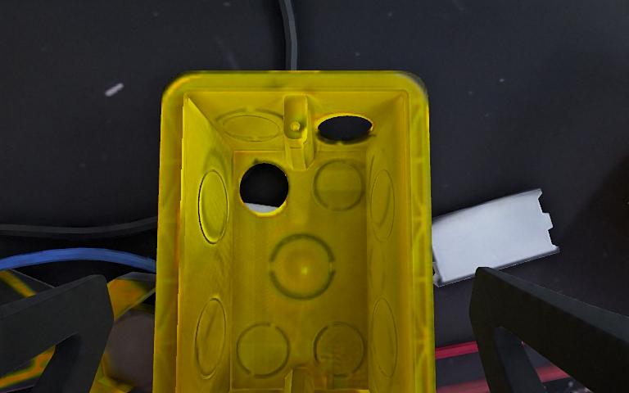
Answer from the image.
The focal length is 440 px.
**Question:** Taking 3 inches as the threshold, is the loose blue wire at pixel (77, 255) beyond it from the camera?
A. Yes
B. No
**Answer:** A. Yes

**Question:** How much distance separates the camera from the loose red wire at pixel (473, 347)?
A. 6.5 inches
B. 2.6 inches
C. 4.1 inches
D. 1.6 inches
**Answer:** A. 6.5 inches

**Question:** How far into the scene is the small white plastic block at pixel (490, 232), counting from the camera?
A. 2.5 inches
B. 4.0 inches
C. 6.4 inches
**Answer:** C. 6.4 inches

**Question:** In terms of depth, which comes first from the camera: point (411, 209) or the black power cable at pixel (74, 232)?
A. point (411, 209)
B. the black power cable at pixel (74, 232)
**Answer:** A. point (411, 209)

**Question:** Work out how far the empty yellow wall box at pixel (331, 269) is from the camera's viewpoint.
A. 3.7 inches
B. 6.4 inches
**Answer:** B. 6.4 inches

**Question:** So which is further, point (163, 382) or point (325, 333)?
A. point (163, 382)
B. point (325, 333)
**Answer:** B. point (325, 333)

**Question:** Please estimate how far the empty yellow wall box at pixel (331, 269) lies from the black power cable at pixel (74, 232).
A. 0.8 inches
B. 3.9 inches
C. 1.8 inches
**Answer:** B. 3.9 inches

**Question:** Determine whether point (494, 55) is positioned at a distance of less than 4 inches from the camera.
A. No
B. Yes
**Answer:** A. No

